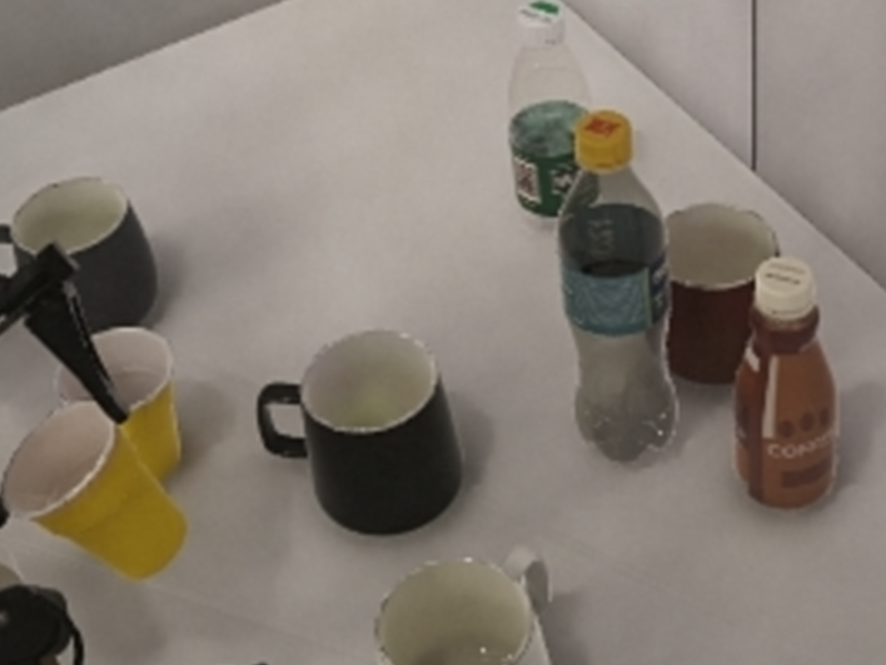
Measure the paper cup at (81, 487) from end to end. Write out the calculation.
True size: about 9.9 cm
Edge pixels: (28, 434), (161, 567)
Size in the image = sqrt((161 - 28)^2 + (567 - 434)^2) = 188 px
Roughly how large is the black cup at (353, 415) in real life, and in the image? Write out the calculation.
True size: about 11.8 cm
Edge pixels: (330, 344), (393, 534)
Size in the image = sqrt((393 - 330)^2 + (534 - 344)^2) = 200 px
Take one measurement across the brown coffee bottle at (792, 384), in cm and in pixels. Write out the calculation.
True size: about 5.5 cm
Edge pixels: (736, 384), (835, 384)
Size in the image = 835 - 736 = 99 px
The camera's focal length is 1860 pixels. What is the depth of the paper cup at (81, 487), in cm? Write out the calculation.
Distance = focal length * true size / size in the image = 1860 * 9.9 / 188 = 97.9 cm
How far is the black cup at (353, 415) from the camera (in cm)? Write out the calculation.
Distance = focal length * true size / size in the image = 1860 * 11.8 / 200 = 109.7 cm
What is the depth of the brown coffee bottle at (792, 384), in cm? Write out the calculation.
Distance = focal length * true size / size in the image = 1860 * 5.5 / 99 = 103.3 cm
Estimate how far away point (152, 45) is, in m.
1.583
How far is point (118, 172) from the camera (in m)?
1.415
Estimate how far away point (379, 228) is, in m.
1.325
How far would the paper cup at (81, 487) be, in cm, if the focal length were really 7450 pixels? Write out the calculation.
Distance = focal length * true size / size in the image = 7450 * 9.9 / 188 = 392.3 cm
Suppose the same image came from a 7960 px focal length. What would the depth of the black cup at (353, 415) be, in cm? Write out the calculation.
Distance = focal length * true size / size in the image = 7960 * 11.8 / 200 = 469.6 cm
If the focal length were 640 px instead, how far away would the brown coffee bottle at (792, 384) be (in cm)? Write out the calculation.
Distance = focal length * true size / size in the image = 640 * 5.5 / 99 = 35.6 cm
